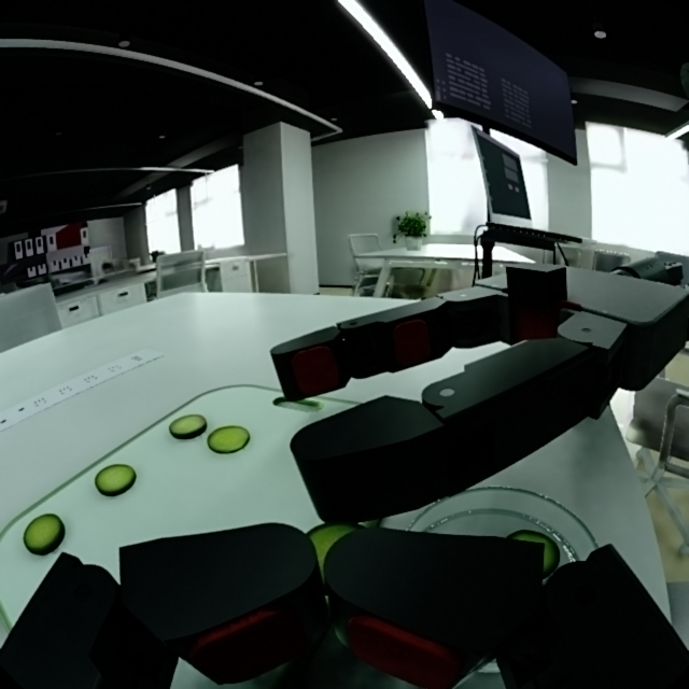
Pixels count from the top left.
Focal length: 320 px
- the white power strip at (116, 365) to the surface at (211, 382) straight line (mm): 198
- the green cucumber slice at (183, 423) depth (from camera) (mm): 238
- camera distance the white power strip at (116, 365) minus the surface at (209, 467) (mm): 203
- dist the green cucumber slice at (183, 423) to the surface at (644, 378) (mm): 331
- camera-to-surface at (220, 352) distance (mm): 435
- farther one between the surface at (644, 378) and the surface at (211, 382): surface at (211, 382)
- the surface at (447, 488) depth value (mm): 118
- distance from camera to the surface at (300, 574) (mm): 64
